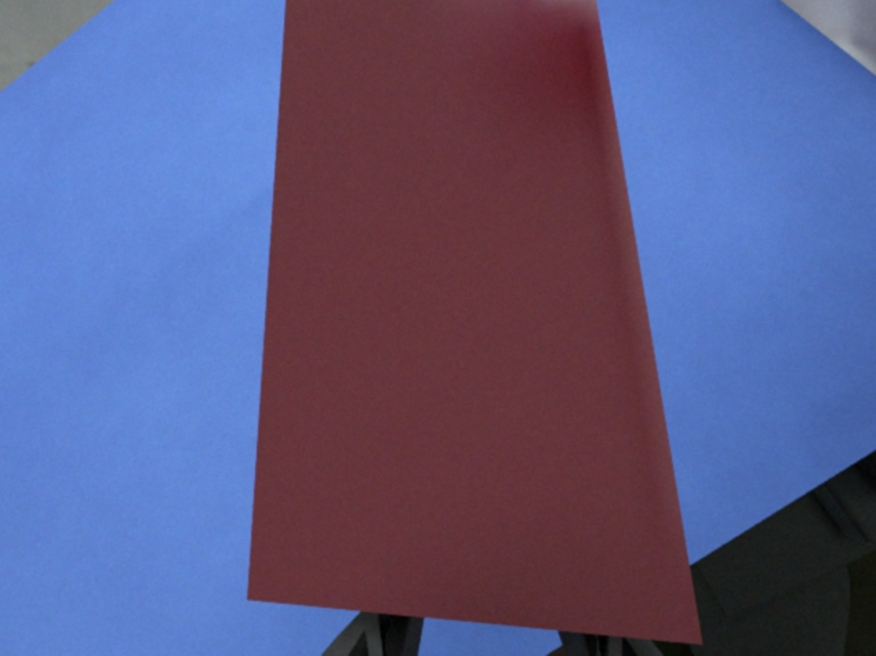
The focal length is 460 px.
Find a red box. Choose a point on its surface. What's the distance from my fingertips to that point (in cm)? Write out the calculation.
Where the fingertips would meet: pixel (487, 572), depth: about 12.0 cm
Red box: pixel (472, 177), depth: about 10.8 cm
Forward = object depth - fingertip depth = 10.8 - 12.0 = -1.2 cm
Right of the fingertips: about -0.4 cm
Down from the fingertips: about -10.0 cm
Straight-line distance = sqrt(forward^2 + right^2 + down^2) = sqrt((-1.2)^2 + (-0.4)^2 + (-10.0)^2) = 10.1 cm
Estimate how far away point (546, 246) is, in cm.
10.0
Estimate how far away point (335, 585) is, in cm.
9.3
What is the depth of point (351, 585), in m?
0.09
